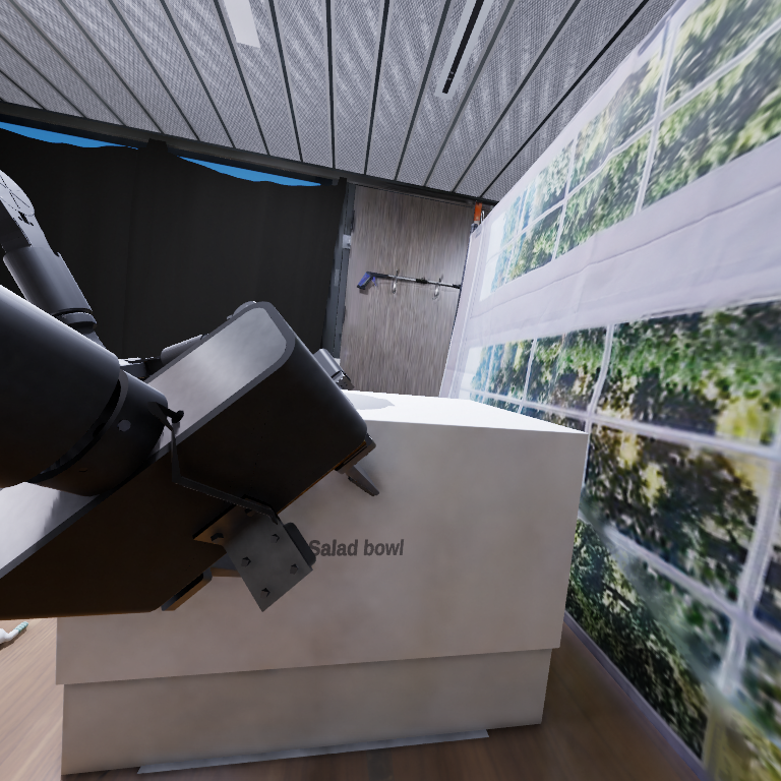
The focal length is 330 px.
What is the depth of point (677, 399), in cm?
34.2
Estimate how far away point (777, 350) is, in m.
0.27
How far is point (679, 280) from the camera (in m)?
0.36
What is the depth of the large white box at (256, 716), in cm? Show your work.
True size ≈ 38.1 cm
Endpoints: (62, 731), (544, 696)
Size in pixels = √((544 - 62)² + (731 - 696)²) = 483 px
Distance = focal length · true size / size in pixels = 330 · 38.1 / 483 = 26.0 cm
